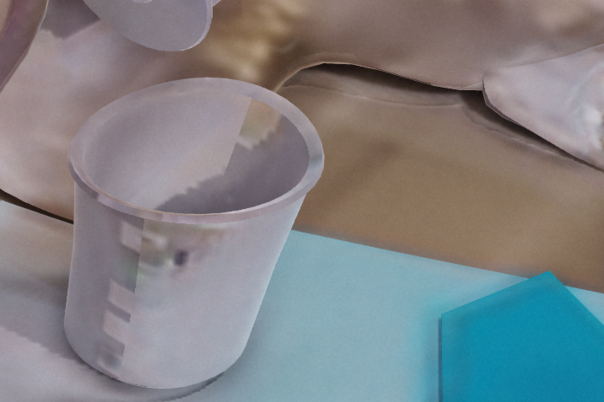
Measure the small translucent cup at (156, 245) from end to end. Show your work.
True size ≈ 6.5 cm
Edge pixels: (101, 372), (231, 79)
Size in the image = sqrt((231 - 101)^2 + (372 - 79)^2) = 321 px
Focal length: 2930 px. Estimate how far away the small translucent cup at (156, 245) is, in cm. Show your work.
Depth = focal length * true size / size in the image = 2930 * 6.5 / 321 = 59.3 cm
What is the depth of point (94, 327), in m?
0.591
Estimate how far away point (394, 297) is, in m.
0.622
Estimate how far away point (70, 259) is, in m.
0.627
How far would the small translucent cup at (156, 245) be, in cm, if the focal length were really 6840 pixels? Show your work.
Depth = focal length * true size / size in the image = 6840 * 6.5 / 321 = 138.5 cm
